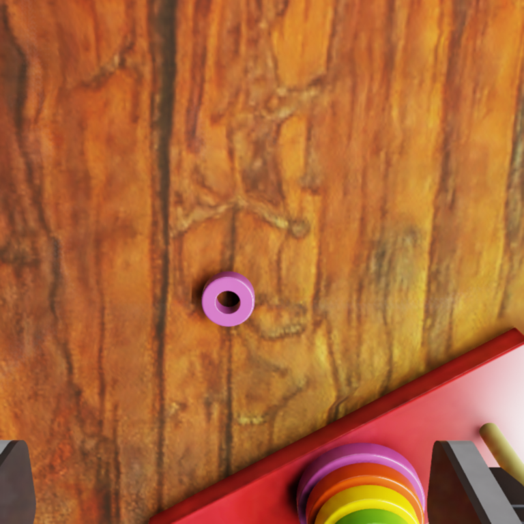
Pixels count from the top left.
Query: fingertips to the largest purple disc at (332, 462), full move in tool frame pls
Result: right by 3.5 centimeters, then down by 6.2 centimeters, then forward by 7.9 centimeters
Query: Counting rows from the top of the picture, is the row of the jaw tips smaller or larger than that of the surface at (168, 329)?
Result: larger
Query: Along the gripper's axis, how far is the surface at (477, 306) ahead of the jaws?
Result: about 10.1 centimeters
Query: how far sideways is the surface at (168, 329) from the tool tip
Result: left by 3.1 centimeters
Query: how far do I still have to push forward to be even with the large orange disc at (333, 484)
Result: about 7.1 centimeters
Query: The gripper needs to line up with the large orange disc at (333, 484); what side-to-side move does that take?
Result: right by 3.4 centimeters
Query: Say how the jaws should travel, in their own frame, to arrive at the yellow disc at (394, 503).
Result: right by 5.5 centimeters, then down by 6.7 centimeters, then forward by 6.2 centimeters
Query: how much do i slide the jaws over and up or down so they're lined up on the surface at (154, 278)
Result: left by 3.5 centimeters, then up by 0.8 centimeters
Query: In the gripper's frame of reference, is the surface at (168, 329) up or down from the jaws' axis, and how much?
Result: down by 1.3 centimeters
